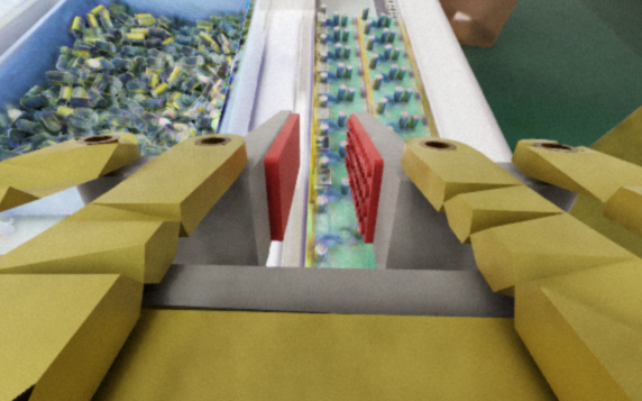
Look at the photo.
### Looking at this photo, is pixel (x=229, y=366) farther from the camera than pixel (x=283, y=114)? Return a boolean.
False

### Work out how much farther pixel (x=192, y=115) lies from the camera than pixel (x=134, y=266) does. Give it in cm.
14.1 cm.

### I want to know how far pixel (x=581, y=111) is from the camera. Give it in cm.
131.2 cm.

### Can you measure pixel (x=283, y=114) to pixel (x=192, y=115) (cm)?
9.4 cm.

